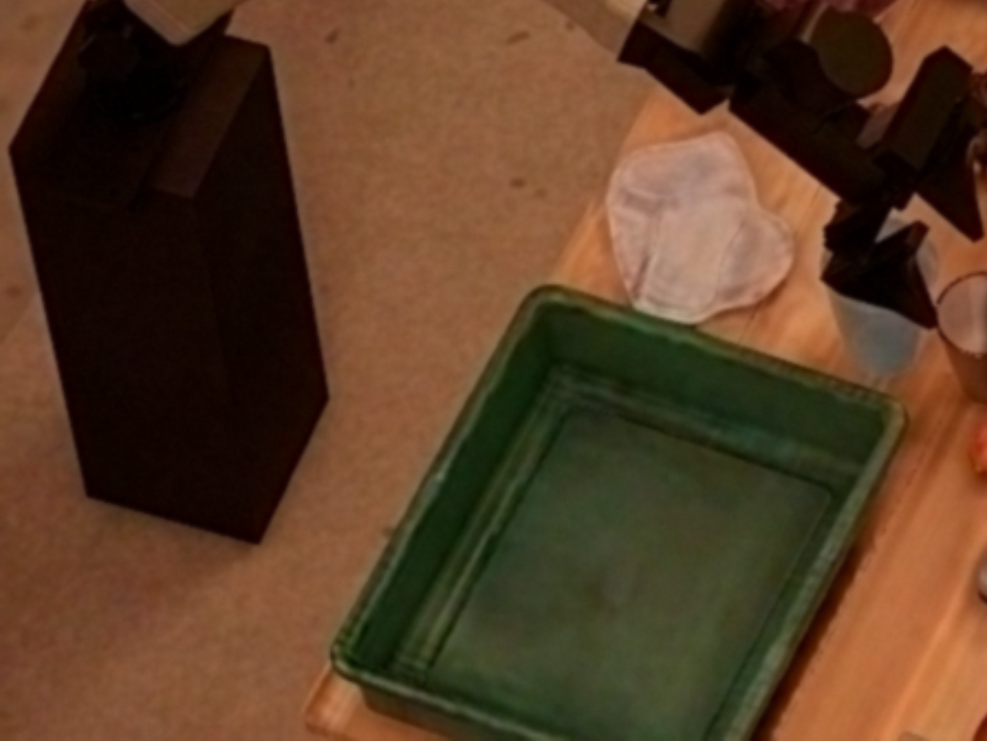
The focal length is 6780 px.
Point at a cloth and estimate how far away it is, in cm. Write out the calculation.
Position in the image: (719, 241)
Endpoints: (615, 254), (759, 205)
Size in the image = √((759 − 615)² + (254 − 205)²) = 152 px
Real size ≈ 10.5 cm
Depth = focal length × real size / size in the image = 6780 × 10.5 / 152 = 468.4 cm
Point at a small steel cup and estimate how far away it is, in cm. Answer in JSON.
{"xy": [968, 307], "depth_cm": 455.3}
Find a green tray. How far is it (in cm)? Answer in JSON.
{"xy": [673, 543], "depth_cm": 450.6}
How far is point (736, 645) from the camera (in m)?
4.458
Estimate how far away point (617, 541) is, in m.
4.509
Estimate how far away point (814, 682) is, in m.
4.444
